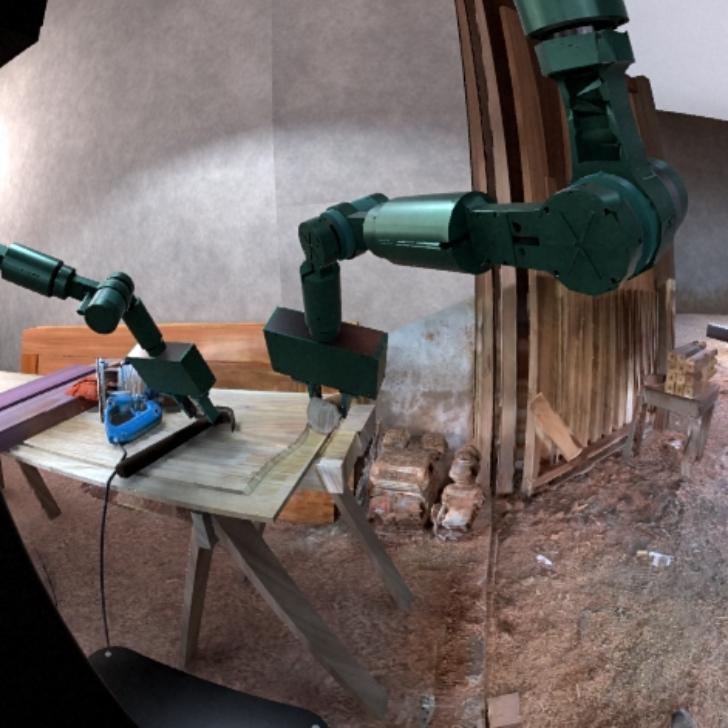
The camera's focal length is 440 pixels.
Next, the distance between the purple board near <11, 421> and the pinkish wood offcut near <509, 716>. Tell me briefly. The distance is about 1.33m.
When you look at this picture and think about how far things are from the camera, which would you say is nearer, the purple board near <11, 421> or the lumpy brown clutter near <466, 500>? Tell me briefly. The purple board sits closer.
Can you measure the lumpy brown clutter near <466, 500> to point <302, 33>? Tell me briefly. It's about 1.92m.
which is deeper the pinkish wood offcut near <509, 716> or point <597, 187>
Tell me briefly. The pinkish wood offcut near <509, 716> is the more distant one.
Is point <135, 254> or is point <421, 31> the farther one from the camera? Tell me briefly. I think point <135, 254>.
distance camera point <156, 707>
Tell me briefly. It's about 0.49m away.
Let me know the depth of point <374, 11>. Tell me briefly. Somewhere near 1.32m.
